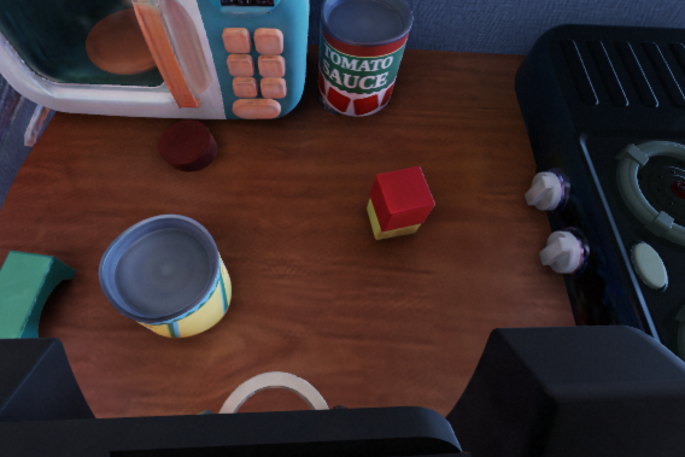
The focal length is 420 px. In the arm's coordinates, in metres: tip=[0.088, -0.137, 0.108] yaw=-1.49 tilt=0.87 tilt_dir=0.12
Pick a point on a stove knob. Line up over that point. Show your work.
Stove knob: at (545, 183)
Where the gripper would land: (281, 417)
Offset right in the picture: about 0.192 m
Offset up in the picture: about 0.140 m
Picture right, in the arm's axes = (cos(yaw), sin(yaw)) = (cos(-1.49), sin(-1.49)) = (0.081, -0.997)
Picture up, in the arm's axes = (-sin(yaw), cos(yaw)) = (0.997, 0.081)
Move = offset right * picture right + offset up * picture up = 0.192 * (0.081, -0.997) + 0.140 * (0.997, 0.081) = (0.155, -0.180) m
Target = tip + move = (0.088, -0.137) + (0.155, -0.180) = (0.243, -0.317) m
Length of the move = sqrt(0.155^2 + (-0.180)^2) = 0.238 m
Lined up to begin with (within 0.02 m)? 0.238 >= 0.02, so no
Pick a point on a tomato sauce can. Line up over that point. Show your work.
Tomato sauce can: at (357, 19)
Where the gripper would land: (281, 417)
Offset right in the picture: about 0.063 m
Offset up in the picture: about 0.266 m
Picture right, in the arm's axes = (cos(yaw), sin(yaw)) = (cos(-1.49), sin(-1.49)) = (0.081, -0.997)
Picture up, in the arm's axes = (-sin(yaw), cos(yaw)) = (0.997, 0.081)
Move = offset right * picture right + offset up * picture up = 0.063 * (0.081, -0.997) + 0.266 * (0.997, 0.081) = (0.270, -0.041) m
Target = tip + move = (0.088, -0.137) + (0.270, -0.041) = (0.358, -0.178) m
Length of the move = sqrt(0.270^2 + (-0.041)^2) = 0.273 m
Lined up to begin with (within 0.02 m)? 0.273 >= 0.02, so no
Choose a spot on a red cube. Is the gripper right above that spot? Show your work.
Red cube: at (410, 206)
Where the gripper would land: (281, 417)
Offset right in the picture: about 0.083 m
Offset up in the picture: about 0.112 m
Picture right, in the arm's axes = (cos(yaw), sin(yaw)) = (cos(-1.49), sin(-1.49)) = (0.081, -0.997)
Picture up, in the arm's axes = (-sin(yaw), cos(yaw)) = (0.997, 0.081)
Move = offset right * picture right + offset up * picture up = 0.083 * (0.081, -0.997) + 0.112 * (0.997, 0.081) = (0.118, -0.074) m
Target = tip + move = (0.088, -0.137) + (0.118, -0.074) = (0.206, -0.211) m
Length of the move = sqrt(0.118^2 + (-0.074)^2) = 0.139 m
Lined up (within 0.02 m)? 0.139 >= 0.02, so no
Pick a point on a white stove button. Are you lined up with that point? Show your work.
White stove button: at (645, 255)
Where the gripper would land: (281, 417)
Offset right in the picture: about 0.231 m
Offset up in the picture: about 0.081 m
Picture right, in the arm's axes = (cos(yaw), sin(yaw)) = (cos(-1.49), sin(-1.49)) = (0.081, -0.997)
Picture up, in the arm's axes = (-sin(yaw), cos(yaw)) = (0.997, 0.081)
Move = offset right * picture right + offset up * picture up = 0.231 * (0.081, -0.997) + 0.081 * (0.997, 0.081) = (0.099, -0.224) m
Target = tip + move = (0.088, -0.137) + (0.099, -0.224) = (0.187, -0.361) m
Length of the move = sqrt(0.099^2 + (-0.224)^2) = 0.245 m
Lined up (within 0.02 m)? 0.245 >= 0.02, so no
